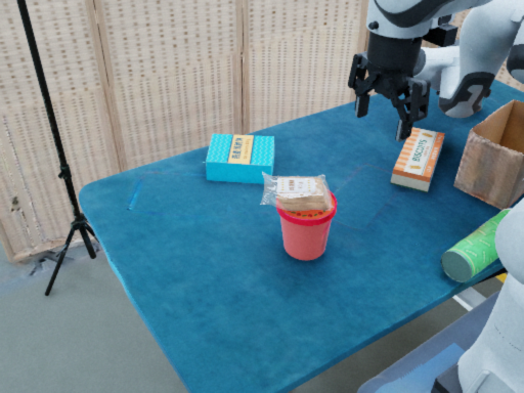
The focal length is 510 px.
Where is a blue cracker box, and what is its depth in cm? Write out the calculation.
Position in the image: (222, 151)
Opposite edges: (206, 157), (274, 160)
Size in the image = sqrt((274 - 206)^2 + (160 - 157)^2) = 68 px
Real size: about 15.9 cm
Depth = focal length * real size / size in the image = 510 * 15.9 / 68 = 119.2 cm
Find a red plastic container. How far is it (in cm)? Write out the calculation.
Position in the image: (294, 244)
Opposite edges: (283, 237), (327, 240)
Size in the image = sqrt((327 - 283)^2 + (240 - 237)^2) = 44 px
Real size: about 8.5 cm
Depth = focal length * real size / size in the image = 510 * 8.5 / 44 = 98.5 cm
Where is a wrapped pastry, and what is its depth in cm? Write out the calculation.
Position in the image: (301, 200)
Opposite edges: (264, 191), (330, 193)
Size in the image = sqrt((330 - 264)^2 + (193 - 191)^2) = 66 px
Real size: about 12.7 cm
Depth = focal length * real size / size in the image = 510 * 12.7 / 66 = 98.1 cm
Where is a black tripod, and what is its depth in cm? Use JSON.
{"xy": [79, 218], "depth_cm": 177.6}
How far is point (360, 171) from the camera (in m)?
1.27
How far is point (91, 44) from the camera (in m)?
1.69
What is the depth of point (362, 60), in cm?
80.9
